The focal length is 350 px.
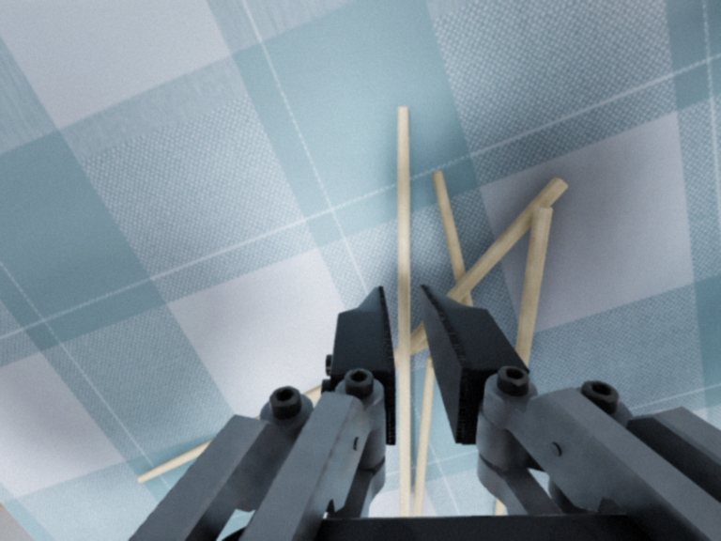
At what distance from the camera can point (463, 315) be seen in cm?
9.2

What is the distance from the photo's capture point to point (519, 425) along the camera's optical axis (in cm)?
5.9

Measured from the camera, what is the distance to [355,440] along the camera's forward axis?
2.11 inches

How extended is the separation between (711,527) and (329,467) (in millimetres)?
39

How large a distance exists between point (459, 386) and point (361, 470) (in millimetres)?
25

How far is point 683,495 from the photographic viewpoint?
37 mm

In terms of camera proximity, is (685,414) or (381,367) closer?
(685,414)

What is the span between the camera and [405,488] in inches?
6.85

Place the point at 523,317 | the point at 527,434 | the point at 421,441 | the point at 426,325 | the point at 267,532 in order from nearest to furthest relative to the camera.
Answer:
the point at 267,532, the point at 527,434, the point at 426,325, the point at 523,317, the point at 421,441

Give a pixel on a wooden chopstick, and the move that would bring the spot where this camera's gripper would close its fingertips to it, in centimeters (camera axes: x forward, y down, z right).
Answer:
(405, 236), offset (1.2, -2.2, 0.3)

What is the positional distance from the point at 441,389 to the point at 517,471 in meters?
0.03

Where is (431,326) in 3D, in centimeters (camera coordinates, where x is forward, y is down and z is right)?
(10.5, 1.7, 2.1)

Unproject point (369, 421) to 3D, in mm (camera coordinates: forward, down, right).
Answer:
(62, 26, 2)

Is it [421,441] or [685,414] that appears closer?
[685,414]

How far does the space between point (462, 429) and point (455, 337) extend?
0.065 feet

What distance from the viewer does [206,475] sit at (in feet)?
0.14

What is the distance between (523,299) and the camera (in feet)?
0.49

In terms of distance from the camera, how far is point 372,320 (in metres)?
0.09
